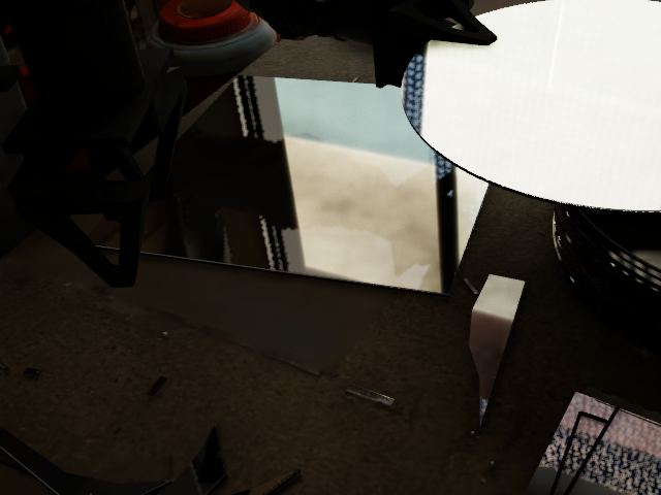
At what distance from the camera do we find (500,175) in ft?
1.804

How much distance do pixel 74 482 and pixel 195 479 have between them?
76mm

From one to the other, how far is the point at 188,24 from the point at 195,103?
15.4cm

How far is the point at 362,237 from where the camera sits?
2.259ft

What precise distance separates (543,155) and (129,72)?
0.902ft

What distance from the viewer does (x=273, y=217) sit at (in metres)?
0.726

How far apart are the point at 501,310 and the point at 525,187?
0.341 feet

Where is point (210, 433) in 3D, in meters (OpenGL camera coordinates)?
(-0.076, -0.118, -0.542)

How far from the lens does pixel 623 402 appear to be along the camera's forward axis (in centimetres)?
48.5

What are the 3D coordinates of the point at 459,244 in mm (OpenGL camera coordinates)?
(100, 2, -667)

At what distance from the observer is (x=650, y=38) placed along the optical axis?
0.682 m

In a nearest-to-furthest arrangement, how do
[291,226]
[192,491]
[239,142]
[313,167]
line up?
[192,491] → [291,226] → [313,167] → [239,142]

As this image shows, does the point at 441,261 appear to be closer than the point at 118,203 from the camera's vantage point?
No

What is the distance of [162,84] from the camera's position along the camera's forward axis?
48.9 cm

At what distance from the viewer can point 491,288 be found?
62.2cm

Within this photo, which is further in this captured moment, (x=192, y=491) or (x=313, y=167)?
(x=313, y=167)

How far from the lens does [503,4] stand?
1.026 meters
